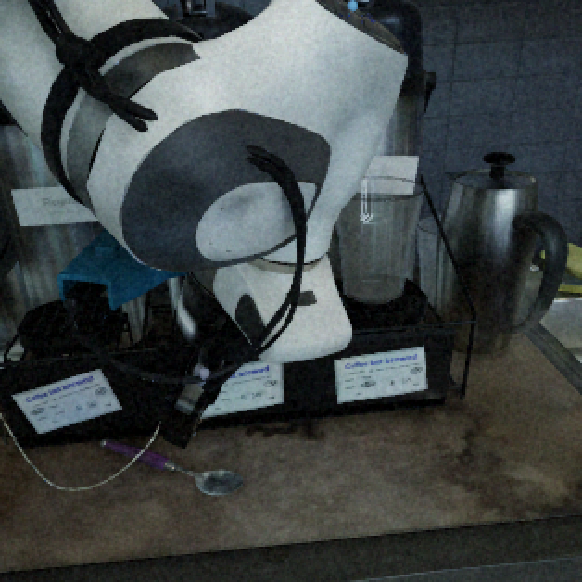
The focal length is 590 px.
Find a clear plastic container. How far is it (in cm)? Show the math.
Pixel: (382, 258)
Opposite edges: (359, 302), (387, 176)
Span in the image = √((387 - 359)² + (302 - 176)²) = 129 px
Physical span ≈ 14.1 cm
Depth = focal length × physical span / span in the image = 590 × 14.1 / 129 = 64.5 cm
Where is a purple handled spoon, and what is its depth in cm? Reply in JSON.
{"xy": [212, 486], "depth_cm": 56.2}
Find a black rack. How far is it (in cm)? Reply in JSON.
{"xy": [264, 386], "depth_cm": 61.2}
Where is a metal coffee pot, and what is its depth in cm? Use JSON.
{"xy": [493, 234], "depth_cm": 65.1}
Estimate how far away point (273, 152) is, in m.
0.26
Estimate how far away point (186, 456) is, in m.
0.60
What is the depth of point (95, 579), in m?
0.48
